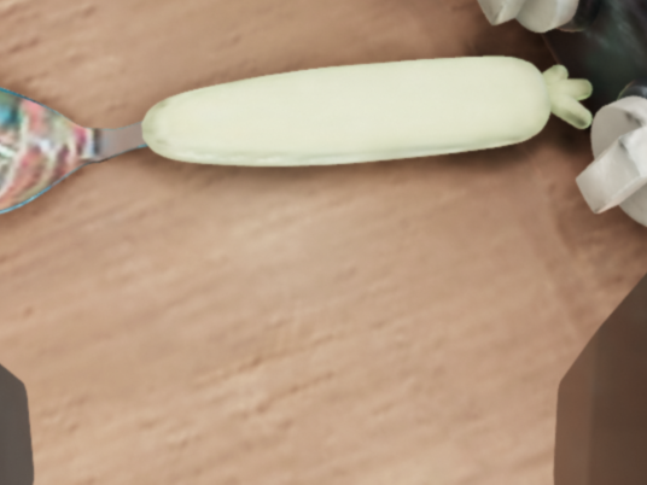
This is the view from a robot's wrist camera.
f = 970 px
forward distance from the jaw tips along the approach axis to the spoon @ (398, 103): 111 mm
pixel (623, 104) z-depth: 192 mm
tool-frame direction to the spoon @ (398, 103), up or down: up
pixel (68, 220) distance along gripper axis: 103 mm
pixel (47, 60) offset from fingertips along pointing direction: 123 mm
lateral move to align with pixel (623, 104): right: 59 mm
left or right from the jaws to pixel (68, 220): left
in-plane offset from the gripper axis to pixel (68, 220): left: 54 mm, down: 12 mm
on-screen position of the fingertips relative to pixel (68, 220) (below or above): below
